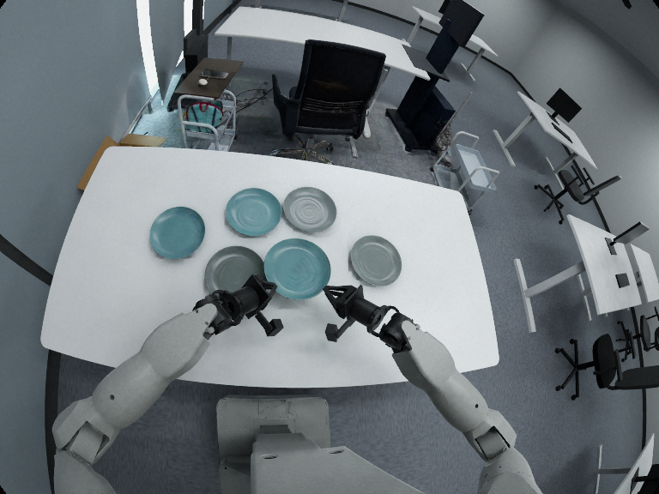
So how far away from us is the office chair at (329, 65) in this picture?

The range from the camera to the office chair at (329, 65) is 114.4 cm.

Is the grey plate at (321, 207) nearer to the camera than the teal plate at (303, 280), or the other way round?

Weighing the teal plate at (303, 280) against the grey plate at (321, 207) for camera distance, the nearer is the teal plate.

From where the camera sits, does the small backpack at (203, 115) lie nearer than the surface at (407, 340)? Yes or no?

no

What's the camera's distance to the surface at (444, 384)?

Looking through the camera, the surface at (444, 384) is about 53.1 cm away.

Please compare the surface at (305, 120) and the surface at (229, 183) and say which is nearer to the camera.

In the comparison between the surface at (305, 120) and the surface at (229, 183), the closer to the camera is the surface at (229, 183).

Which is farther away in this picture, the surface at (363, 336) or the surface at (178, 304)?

Comparing how far the surface at (363, 336) and the surface at (178, 304) are from the camera, the farther is the surface at (363, 336).

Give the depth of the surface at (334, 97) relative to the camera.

The photo places the surface at (334, 97) at a depth of 137.0 cm.

